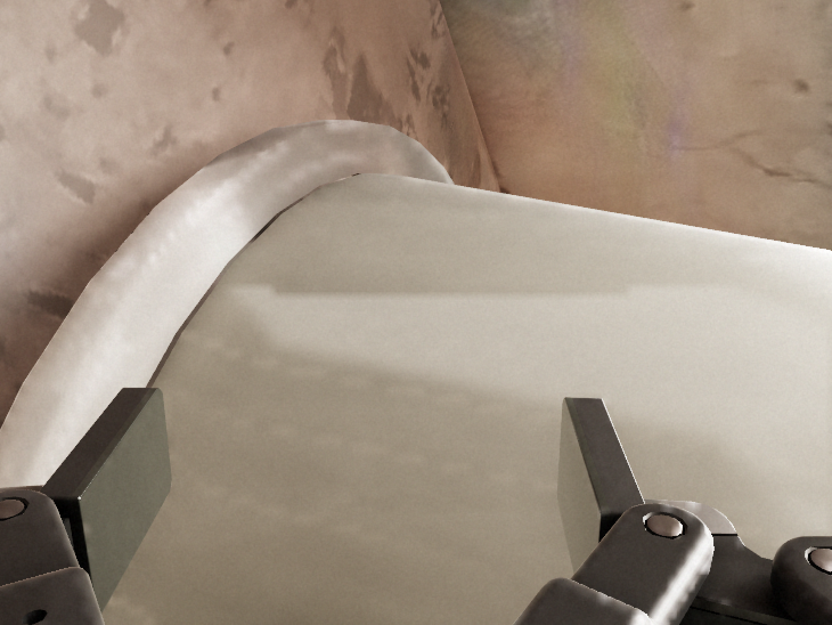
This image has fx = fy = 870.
fingertips to the spot at pixel x=375, y=146 along approach axis:
23.6 centimeters
tool-frame planar end effector move to the spot at pixel x=267, y=181:
4.8 centimeters left; 1.2 centimeters up
tool tip to the spot at pixel x=267, y=181 along axis:
15.3 centimeters
side shift to align with the spot at pixel x=182, y=415:
5.8 centimeters left
forward reach from fingertips to the spot at pixel x=182, y=415:
7.0 centimeters
